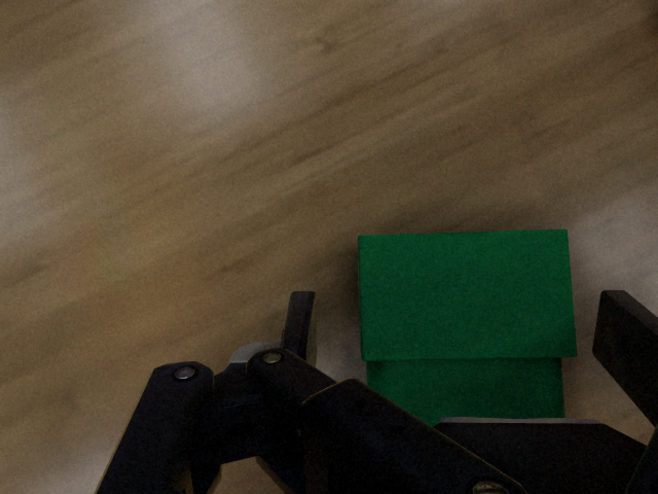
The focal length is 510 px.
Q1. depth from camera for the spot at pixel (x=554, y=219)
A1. The camera is 185mm from the spot at pixel (x=554, y=219).

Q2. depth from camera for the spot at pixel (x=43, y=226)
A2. The camera is 194mm from the spot at pixel (x=43, y=226).

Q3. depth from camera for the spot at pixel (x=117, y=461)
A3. The camera is 84mm from the spot at pixel (x=117, y=461).

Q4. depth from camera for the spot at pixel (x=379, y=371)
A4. The camera is 154mm from the spot at pixel (x=379, y=371).

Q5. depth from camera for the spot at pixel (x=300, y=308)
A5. The camera is 146mm from the spot at pixel (x=300, y=308).

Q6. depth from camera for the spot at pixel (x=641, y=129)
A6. The camera is 187mm from the spot at pixel (x=641, y=129).

